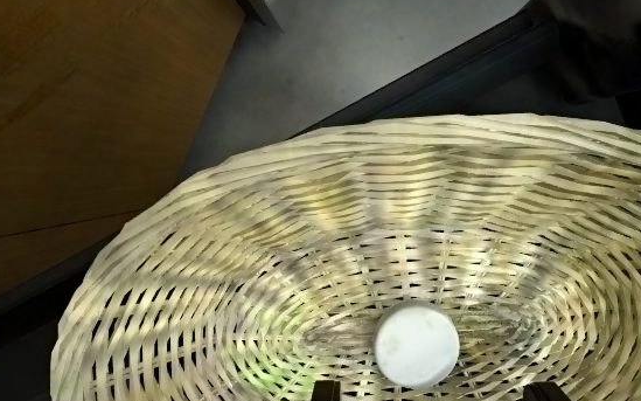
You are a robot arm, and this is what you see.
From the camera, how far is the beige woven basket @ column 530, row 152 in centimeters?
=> 10.4 cm
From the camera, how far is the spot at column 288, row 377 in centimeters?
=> 16.9 cm
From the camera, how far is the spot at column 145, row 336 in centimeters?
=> 14.3 cm
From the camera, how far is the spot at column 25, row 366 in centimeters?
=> 18.6 cm
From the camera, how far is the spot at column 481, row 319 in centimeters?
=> 15.5 cm
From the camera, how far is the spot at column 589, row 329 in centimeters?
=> 15.2 cm
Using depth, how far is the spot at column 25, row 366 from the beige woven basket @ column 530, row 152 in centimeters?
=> 22.2 cm
